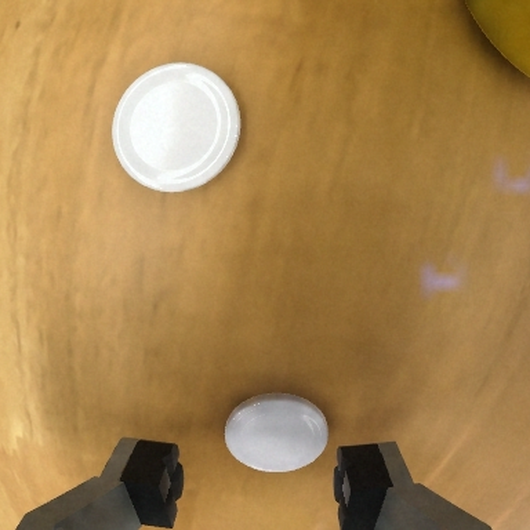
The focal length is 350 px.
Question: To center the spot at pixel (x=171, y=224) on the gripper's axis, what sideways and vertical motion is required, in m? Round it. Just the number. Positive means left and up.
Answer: (+0.02, +0.06)

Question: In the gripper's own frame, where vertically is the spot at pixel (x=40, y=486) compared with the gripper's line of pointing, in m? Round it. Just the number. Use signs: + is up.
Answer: -0.05

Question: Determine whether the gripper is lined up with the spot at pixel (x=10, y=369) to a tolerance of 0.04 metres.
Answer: no

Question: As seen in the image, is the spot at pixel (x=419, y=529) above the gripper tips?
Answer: no

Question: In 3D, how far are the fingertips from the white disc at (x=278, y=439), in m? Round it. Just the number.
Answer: 0.01

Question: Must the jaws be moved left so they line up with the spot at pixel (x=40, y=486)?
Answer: yes

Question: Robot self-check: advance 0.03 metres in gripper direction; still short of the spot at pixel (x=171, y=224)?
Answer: no

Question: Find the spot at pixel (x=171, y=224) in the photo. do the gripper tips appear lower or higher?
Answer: lower

